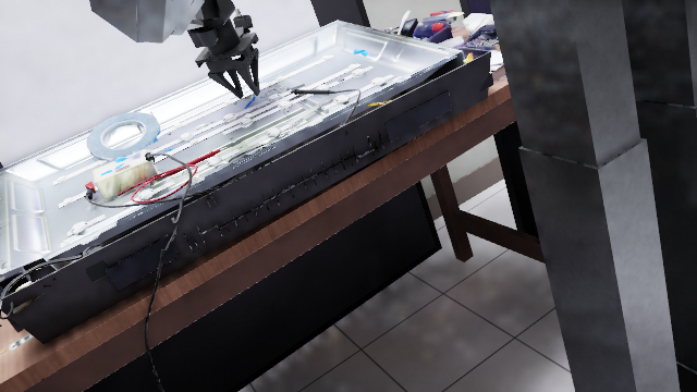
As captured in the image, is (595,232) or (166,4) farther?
(166,4)

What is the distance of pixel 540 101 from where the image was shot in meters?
0.406

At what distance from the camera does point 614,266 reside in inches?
16.43

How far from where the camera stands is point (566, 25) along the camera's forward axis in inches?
13.89

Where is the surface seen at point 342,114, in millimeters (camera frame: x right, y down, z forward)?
(-9, -124, 910)

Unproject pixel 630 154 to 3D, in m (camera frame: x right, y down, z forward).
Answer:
(0.186, -0.028, 0.395)

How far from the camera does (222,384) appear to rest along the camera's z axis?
1.638 m

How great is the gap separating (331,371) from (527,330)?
0.525m

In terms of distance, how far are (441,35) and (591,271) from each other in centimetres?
90.2

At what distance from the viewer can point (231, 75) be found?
1.090 metres

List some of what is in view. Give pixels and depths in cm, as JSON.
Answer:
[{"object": "beige led tester box", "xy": [138, 170], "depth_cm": 91.5}, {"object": "led strip", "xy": [277, 97], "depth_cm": 106.7}]

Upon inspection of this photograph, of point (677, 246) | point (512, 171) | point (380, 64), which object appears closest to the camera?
point (677, 246)

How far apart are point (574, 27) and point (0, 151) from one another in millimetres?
1049

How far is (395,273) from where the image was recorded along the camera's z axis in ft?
6.145

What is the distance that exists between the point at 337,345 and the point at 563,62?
4.702 feet

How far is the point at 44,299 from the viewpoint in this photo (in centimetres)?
70.3

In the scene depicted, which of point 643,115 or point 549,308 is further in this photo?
point 549,308

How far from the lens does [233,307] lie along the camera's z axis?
5.266 ft
